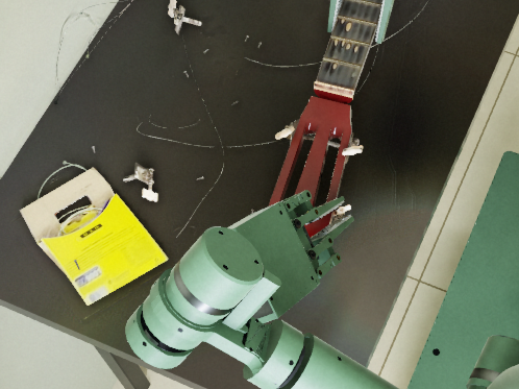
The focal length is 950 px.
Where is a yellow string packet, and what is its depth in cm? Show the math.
Pixel: (96, 249)
Opposite edges: (53, 261), (124, 203)
Span in the image = sqrt((124 - 53)^2 + (261 - 203)^2) = 92 px
Physical span: about 10.7 cm
Distance from the camera = focal length * physical span / span in the image = 950 * 10.7 / 92 = 110.5 cm
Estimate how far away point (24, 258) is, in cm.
112.2
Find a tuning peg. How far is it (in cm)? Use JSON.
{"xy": [147, 174], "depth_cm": 114.4}
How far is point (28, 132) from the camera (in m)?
1.194
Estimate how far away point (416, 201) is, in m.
1.151
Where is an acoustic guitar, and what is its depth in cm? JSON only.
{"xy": [319, 116], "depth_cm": 110.9}
